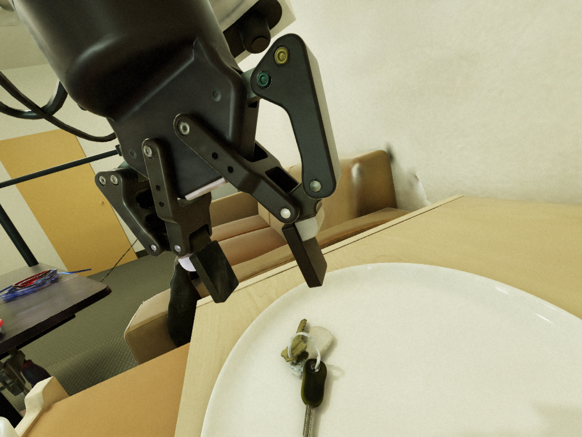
* **distance camera to the keys at pixel <310, 344>:** 7.7 in
* **distance camera to the spot at <524, 203>:** 14.1 in
* **distance camera to the spot at <506, 0>:** 13.0 in
* **distance camera to the spot at <13, 288>:** 26.0 in
* **distance camera to the spot at <208, 13>:** 3.6 in
* **distance camera to the spot at <500, 404>:** 5.1 in
* **3D distance between the spot at <500, 404> and the keys at pixel <310, 344>:** 4.9 in
* **lens-to-spot at <491, 106> distance:** 15.3 in
